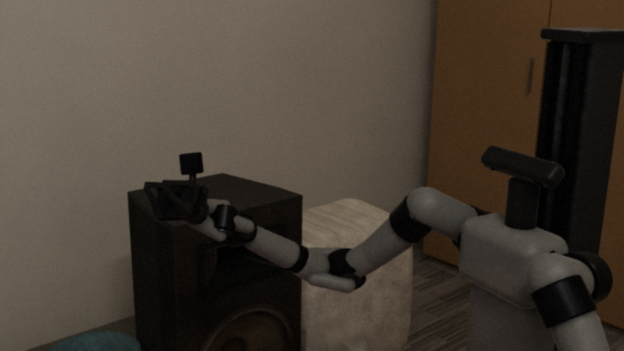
I need to know: is pixel <27, 83> over 1 meter from the camera? Answer: Yes.
Along the viewing direction, how far away is pixel <296, 302> (m)? Digits only. Answer: 2.04
Need depth of pixel <91, 64> from the camera. Use m. Digits only. Answer: 2.23
What's the depth of pixel <338, 296> in this frame (m)? Digits only. Answer: 2.14
